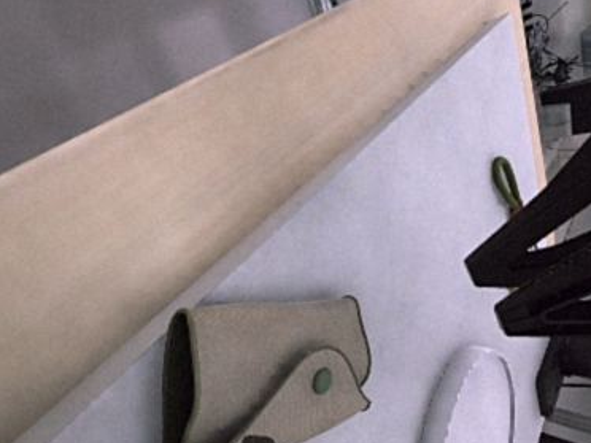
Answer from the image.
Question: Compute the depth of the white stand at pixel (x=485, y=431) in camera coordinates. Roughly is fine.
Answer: 34 centimetres

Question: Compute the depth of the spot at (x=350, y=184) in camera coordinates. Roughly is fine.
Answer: 23 centimetres

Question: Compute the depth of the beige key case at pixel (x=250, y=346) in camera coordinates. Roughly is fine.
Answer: 14 centimetres

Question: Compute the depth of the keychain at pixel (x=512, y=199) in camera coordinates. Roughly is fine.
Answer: 41 centimetres

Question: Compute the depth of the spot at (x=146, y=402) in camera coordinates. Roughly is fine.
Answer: 13 centimetres

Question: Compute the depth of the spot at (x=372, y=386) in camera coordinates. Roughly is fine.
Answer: 24 centimetres

